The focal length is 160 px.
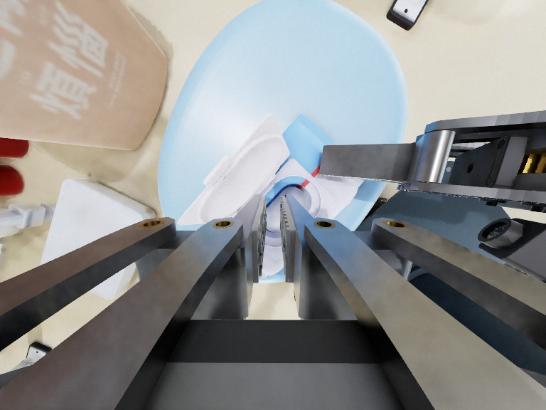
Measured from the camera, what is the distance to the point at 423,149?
80 millimetres

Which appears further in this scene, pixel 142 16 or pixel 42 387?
pixel 142 16

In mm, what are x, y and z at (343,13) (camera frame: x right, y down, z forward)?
(69, -186, 156)

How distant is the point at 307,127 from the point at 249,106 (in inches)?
2.81

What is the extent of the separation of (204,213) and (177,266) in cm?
8.6

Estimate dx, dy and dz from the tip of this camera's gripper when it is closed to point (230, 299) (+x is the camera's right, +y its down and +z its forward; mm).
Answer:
(-12, 22, -61)

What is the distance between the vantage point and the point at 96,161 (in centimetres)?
63.7

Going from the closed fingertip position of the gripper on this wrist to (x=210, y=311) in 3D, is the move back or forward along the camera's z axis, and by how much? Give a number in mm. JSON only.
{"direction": "back", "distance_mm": 59}

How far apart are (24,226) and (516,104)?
5.830ft

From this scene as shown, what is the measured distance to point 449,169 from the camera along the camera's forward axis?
364mm

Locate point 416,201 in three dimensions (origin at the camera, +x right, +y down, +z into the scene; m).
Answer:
(0.338, -0.009, 0.377)

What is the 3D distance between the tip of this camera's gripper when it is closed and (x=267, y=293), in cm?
72.1

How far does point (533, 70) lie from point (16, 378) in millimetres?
1143

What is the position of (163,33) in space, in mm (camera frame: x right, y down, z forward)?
(-381, -592, 554)

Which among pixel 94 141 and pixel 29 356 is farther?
pixel 29 356

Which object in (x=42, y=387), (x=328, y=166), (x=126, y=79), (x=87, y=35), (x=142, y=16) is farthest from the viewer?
(x=142, y=16)

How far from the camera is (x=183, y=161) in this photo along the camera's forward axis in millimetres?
187

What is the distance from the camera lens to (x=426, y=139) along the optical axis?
7.9cm

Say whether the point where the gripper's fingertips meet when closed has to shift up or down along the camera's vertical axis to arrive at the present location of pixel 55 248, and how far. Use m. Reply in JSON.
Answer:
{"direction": "down", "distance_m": 0.159}

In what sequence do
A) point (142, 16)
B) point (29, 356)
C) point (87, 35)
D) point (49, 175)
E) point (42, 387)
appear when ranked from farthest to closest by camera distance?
point (29, 356), point (49, 175), point (142, 16), point (87, 35), point (42, 387)

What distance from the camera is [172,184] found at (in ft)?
0.622

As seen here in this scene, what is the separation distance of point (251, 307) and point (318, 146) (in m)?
0.792

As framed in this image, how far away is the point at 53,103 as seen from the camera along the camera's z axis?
13.33 inches

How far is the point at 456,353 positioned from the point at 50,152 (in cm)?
111.6

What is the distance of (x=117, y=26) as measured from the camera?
1.242ft

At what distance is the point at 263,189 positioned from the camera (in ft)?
0.478

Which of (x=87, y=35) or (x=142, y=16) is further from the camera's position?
(x=142, y=16)
